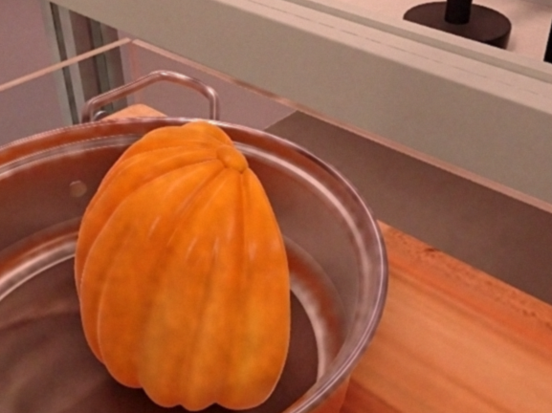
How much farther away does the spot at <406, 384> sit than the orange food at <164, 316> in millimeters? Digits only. 30
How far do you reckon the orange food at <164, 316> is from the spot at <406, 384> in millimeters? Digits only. 56
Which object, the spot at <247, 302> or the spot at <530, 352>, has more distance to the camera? spot at <530, 352>
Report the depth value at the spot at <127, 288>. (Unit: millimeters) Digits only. 118
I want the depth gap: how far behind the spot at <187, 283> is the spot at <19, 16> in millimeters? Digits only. 1537
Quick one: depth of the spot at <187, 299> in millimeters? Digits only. 114
